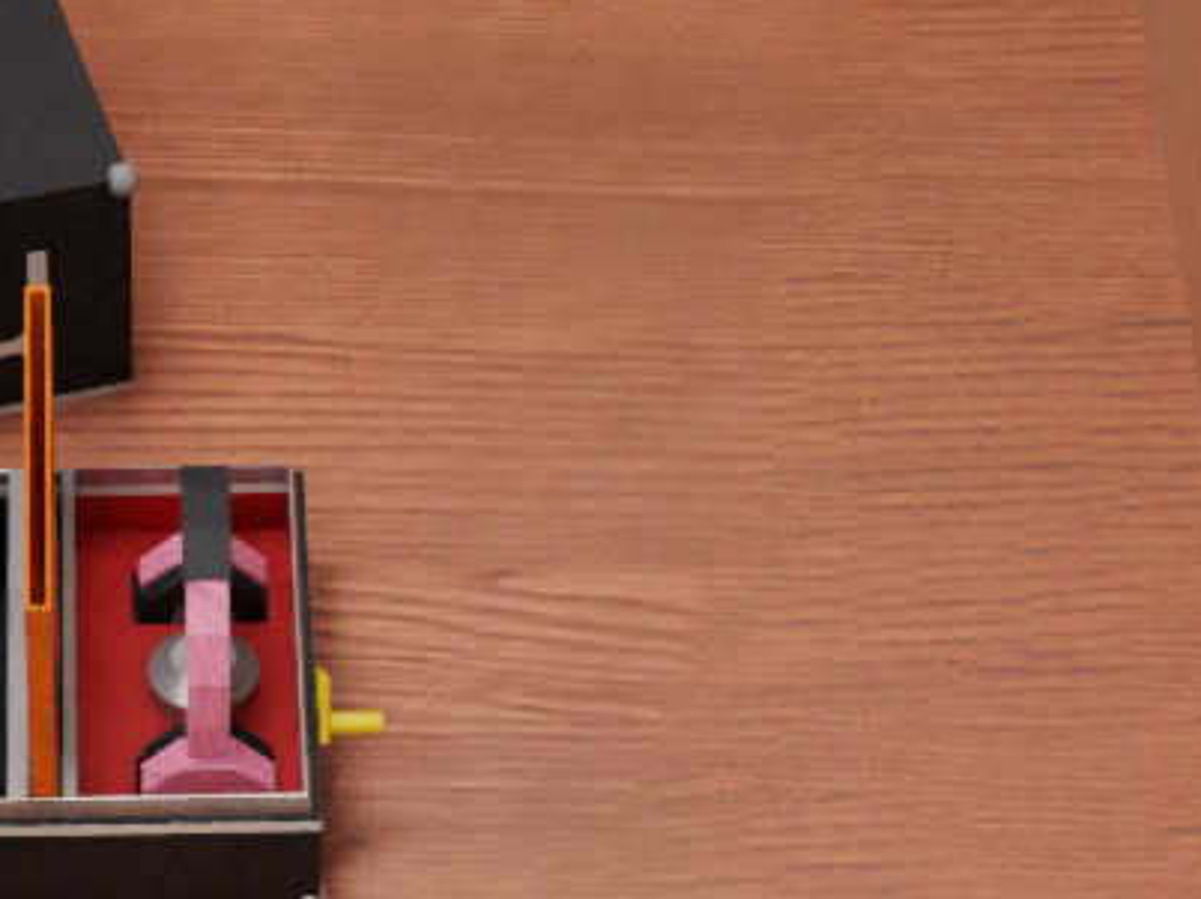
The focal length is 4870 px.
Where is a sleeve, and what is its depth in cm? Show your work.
Position in the image: (49, 786)
Edge pixels: (41, 287), (41, 796)
Apparent size = 796 − 287 = 509 px
True size ≈ 17.3 cm
Distance = focal length × true size ÷ apparent size = 4870 × 17.3 ÷ 509 = 165.5 cm
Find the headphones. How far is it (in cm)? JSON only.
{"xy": [225, 763], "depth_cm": 161.0}
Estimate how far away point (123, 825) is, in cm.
158.9
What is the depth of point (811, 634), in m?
1.720
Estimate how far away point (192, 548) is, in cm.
158.7
